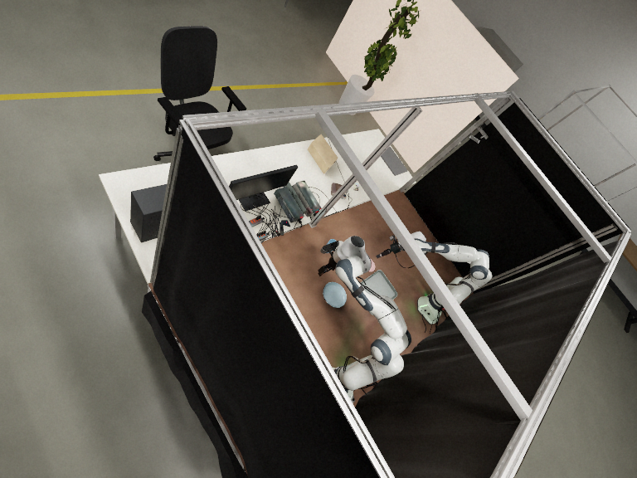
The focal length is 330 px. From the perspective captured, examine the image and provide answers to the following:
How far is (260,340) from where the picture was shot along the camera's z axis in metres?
0.92

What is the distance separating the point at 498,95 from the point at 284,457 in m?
2.41

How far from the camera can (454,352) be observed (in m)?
1.92

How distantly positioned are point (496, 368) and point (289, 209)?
172.1 cm

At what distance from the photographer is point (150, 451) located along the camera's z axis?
6.632 ft

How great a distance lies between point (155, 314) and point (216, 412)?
0.61m

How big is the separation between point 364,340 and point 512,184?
164.9 centimetres

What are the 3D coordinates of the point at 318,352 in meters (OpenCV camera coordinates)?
(-0.001, 0.260, 0.751)

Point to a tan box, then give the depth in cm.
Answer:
[320,153], 280.3 cm

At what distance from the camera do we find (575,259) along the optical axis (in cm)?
226.2

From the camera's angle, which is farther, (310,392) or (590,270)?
(590,270)

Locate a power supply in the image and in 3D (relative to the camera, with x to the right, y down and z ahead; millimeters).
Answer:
[311,200], at (-55, -301, 2553)

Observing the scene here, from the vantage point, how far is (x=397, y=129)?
171.1cm

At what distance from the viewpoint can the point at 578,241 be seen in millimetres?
2279

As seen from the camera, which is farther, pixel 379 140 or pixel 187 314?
pixel 379 140

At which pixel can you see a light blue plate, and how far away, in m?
(338, 296), 2.308 m

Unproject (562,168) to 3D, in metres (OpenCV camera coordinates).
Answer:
(1.695, -0.492, 2.270)

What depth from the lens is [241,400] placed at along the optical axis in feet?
4.24

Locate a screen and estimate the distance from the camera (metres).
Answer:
[270, 179], 2.218 metres

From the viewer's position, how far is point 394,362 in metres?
1.49

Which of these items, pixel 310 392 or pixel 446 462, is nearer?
pixel 310 392
